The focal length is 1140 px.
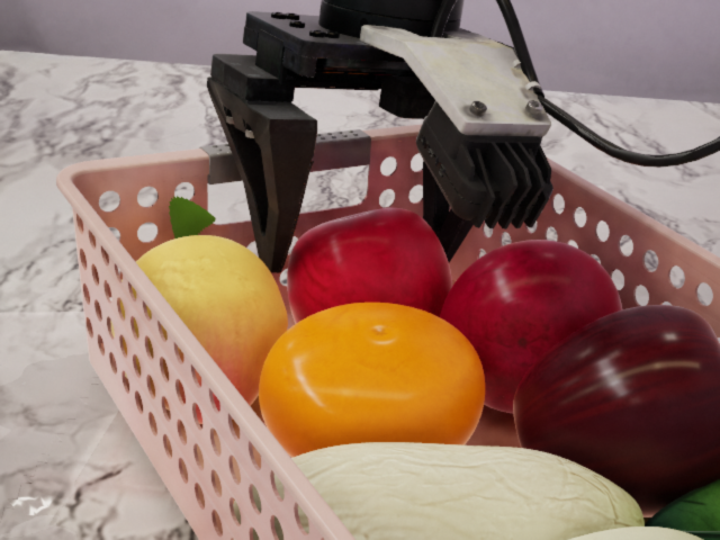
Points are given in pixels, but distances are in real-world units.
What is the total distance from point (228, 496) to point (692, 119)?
23.80 inches

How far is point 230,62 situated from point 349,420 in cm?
15.9

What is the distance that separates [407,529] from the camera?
0.349 metres

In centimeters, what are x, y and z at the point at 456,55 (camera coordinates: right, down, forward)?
(3.5, -7.7, 41.0)

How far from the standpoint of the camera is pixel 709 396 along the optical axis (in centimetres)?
37.4

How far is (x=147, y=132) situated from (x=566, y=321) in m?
0.400

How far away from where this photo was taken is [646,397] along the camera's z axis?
375 millimetres

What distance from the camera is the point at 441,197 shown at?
0.515 meters

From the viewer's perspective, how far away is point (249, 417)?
307 millimetres

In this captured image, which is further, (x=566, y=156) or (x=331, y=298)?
(x=566, y=156)

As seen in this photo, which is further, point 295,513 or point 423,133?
point 423,133

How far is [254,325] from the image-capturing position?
42.6 cm

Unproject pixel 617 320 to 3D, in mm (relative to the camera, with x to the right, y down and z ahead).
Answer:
(91, 18, 403)

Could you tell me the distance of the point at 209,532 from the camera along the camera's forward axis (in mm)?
370

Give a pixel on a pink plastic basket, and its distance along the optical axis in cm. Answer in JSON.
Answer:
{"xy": [187, 462], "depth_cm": 37.7}

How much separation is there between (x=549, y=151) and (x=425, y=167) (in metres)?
0.267

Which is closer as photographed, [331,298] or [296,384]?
[296,384]

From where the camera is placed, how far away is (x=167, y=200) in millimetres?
476
